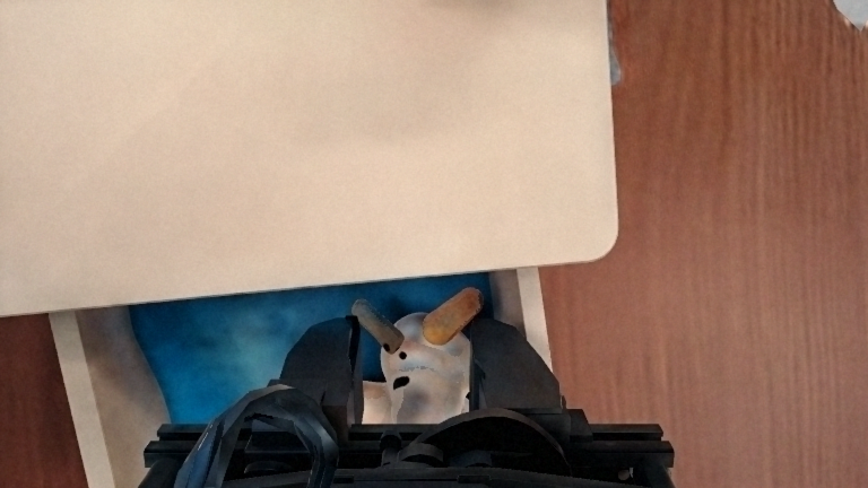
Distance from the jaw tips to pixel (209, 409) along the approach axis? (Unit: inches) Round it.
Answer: 1in
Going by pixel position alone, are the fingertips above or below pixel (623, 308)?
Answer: Below
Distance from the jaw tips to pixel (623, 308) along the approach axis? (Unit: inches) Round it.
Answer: 3in
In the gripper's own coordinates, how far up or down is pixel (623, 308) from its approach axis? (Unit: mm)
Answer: Down: 18mm
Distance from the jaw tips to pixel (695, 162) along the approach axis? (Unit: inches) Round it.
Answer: 4in
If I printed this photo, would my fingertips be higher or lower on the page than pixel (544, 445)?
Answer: Higher
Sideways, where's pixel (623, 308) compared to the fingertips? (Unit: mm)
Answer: Right: 77mm
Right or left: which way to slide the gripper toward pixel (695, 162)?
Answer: Right
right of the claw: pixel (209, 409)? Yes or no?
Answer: No
